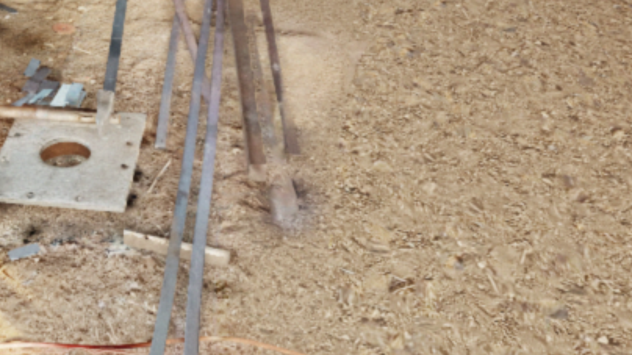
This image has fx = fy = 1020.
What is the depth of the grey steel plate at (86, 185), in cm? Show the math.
Physical size ≈ 30.3 cm
Opposite edges: (0, 151), (135, 163)
Size in the image = sqrt((135 - 0)^2 + (163 - 151)^2) = 136 px
Distance = focal length * physical size / size in the image = 1020 * 30.3 / 136 = 227.2 cm
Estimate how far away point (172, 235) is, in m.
2.156
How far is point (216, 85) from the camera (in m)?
2.686
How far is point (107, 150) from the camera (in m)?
2.299
